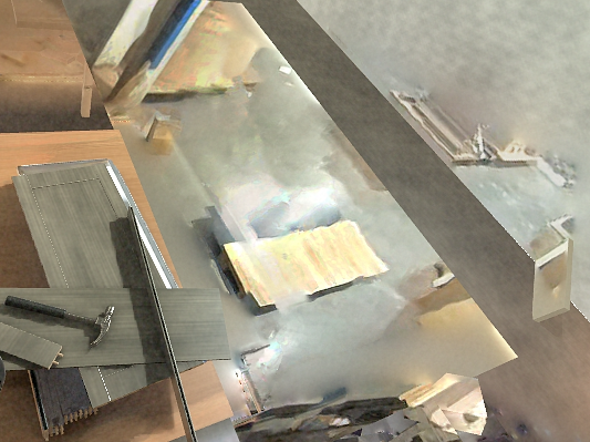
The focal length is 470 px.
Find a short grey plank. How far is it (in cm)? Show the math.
Pixel: (30, 352)
Endpoints: (20, 359), (30, 333)
Span in pixels = sqrt((30 - 20)**2 + (359 - 333)**2) = 28 px
Actual span ~ 6.4 cm
Distance from the camera = focal length * actual span / span in pixels = 470 * 6.4 / 28 = 107.4 cm
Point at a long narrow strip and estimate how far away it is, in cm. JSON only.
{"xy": [187, 427], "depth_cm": 107.7}
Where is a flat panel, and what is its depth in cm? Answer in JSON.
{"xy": [130, 316], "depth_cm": 125.3}
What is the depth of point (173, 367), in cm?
115.1
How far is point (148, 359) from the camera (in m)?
1.19
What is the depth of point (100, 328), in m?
1.20
